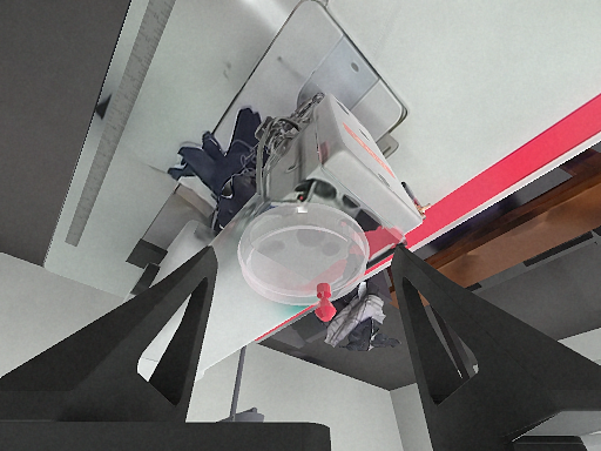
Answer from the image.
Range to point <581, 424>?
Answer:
Depth: 5.5 centimeters.
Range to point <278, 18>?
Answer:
Depth: 26.3 centimeters.
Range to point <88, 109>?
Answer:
Depth: 102.1 centimeters.
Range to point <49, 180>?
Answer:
Depth: 123.2 centimeters.
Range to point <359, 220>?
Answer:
Depth: 14.9 centimeters.
